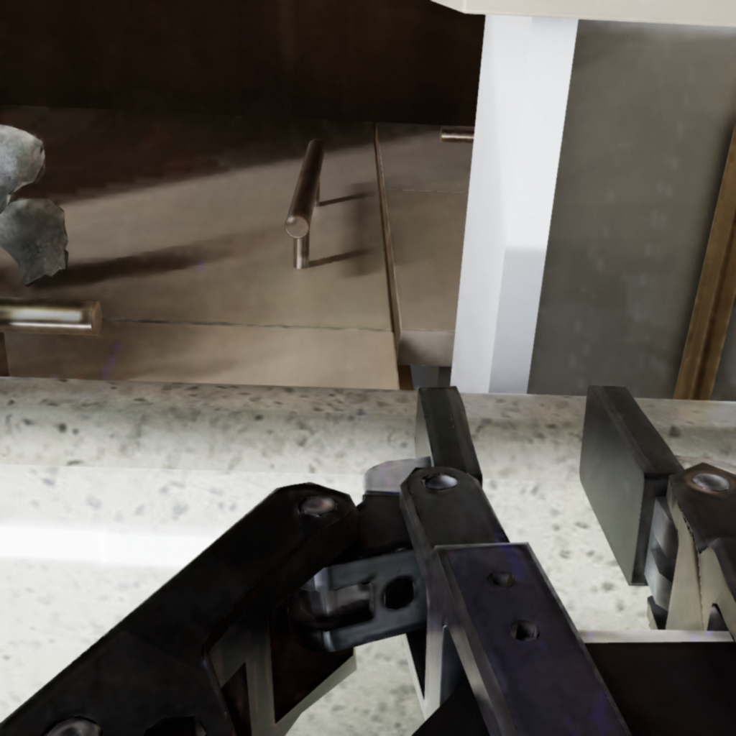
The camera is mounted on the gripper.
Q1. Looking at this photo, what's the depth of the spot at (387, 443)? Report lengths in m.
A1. about 0.218 meters

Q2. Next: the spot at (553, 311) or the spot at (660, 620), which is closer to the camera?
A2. the spot at (660, 620)

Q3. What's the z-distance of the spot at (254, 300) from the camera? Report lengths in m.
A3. about 0.406 meters

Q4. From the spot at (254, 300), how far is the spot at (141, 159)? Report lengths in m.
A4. about 0.334 meters

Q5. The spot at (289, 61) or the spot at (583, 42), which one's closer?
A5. the spot at (583, 42)

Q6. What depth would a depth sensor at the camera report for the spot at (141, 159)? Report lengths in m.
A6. about 0.684 meters

